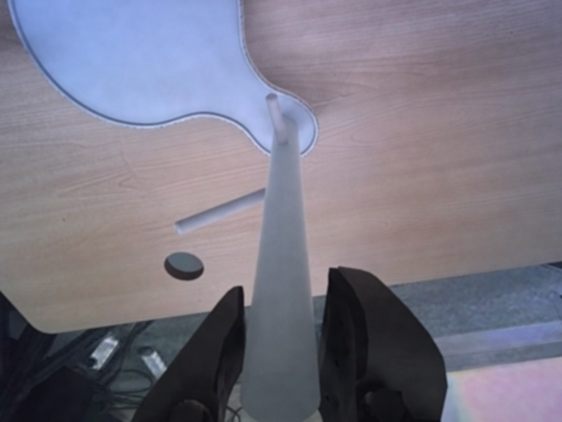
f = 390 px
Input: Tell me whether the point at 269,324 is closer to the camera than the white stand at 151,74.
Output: yep
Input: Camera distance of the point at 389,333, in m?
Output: 0.083
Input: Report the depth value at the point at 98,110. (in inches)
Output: 12.5
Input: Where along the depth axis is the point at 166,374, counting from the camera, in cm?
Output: 9.6
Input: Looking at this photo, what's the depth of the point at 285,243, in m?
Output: 0.145
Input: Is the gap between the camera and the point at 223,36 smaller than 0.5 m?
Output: yep
